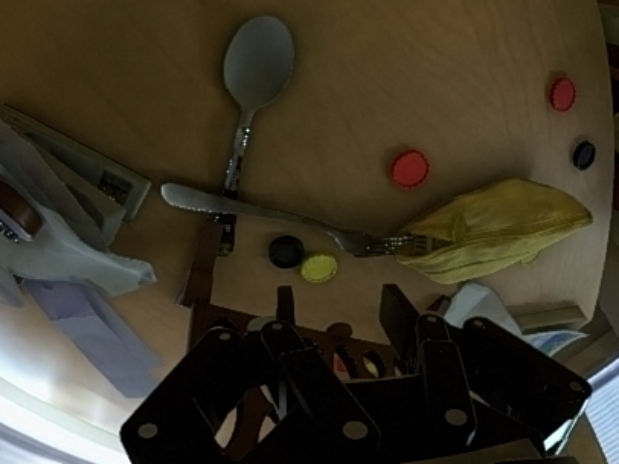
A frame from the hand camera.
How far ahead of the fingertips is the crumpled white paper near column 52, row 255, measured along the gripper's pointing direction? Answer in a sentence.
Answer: Looking down the gripper's axis, the fingertips are behind the crumpled white paper near column 52, row 255 by 67 mm.
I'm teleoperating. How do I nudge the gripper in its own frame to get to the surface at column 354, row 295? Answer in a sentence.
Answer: Move the gripper 48 mm to the right, 72 mm down and 157 mm forward.
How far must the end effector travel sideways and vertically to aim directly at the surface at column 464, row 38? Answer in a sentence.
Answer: The gripper is lined up with the surface at column 464, row 38 once it moves 102 mm to the right and 160 mm up.
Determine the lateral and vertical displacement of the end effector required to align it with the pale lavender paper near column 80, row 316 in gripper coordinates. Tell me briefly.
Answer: Go 245 mm to the left and 89 mm down.
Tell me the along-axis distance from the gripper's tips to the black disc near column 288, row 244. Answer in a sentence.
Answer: To be level with the black disc near column 288, row 244, the gripper must still advance 122 mm.
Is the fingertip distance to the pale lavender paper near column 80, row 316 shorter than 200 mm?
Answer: no
